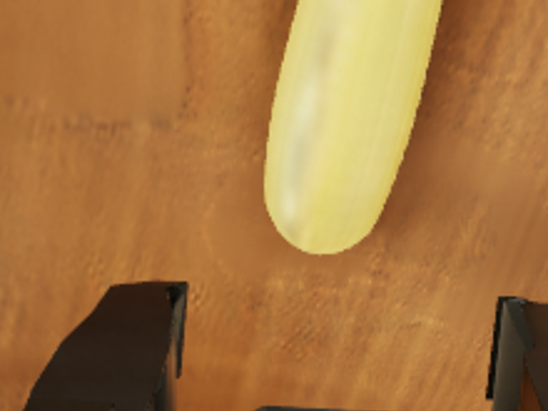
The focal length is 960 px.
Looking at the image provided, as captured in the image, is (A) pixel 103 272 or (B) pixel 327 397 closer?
(A) pixel 103 272

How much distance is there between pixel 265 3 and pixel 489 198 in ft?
0.250

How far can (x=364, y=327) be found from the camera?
0.266 meters

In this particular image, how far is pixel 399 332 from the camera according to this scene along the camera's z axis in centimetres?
26.7

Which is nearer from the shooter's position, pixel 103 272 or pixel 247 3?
pixel 247 3

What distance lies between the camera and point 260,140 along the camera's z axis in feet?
0.779

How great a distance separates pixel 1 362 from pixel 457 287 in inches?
5.10

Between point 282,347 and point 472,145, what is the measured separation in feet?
0.259

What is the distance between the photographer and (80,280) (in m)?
0.261

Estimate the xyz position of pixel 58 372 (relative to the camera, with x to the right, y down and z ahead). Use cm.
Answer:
(-2.8, 2.2, 12.8)

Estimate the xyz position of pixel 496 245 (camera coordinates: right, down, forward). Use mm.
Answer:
(58, 10, 252)

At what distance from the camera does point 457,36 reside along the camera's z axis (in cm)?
22.2

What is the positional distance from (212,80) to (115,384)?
11.6 cm

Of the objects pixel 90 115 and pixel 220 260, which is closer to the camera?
pixel 90 115

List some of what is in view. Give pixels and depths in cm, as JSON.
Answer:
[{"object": "yellow vegetable", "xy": [342, 163], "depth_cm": 20.4}]

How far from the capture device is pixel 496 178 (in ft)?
0.792

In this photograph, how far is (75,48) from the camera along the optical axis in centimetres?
22.6

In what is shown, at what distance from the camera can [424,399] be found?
279 mm
